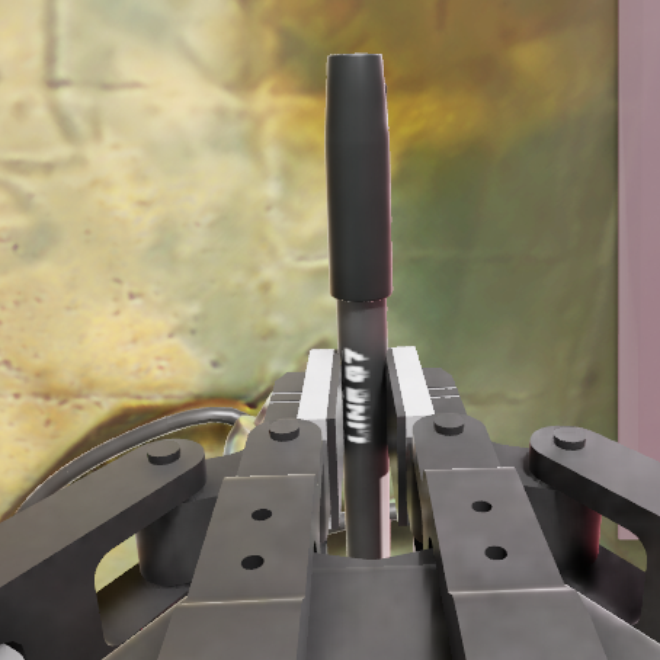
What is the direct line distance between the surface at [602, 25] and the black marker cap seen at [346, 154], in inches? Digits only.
4.0

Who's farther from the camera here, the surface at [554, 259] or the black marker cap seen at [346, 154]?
surface at [554, 259]

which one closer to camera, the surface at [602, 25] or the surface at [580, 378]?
surface at [602, 25]

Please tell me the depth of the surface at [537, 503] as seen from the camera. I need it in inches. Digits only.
4.3

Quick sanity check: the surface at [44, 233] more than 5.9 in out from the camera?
yep

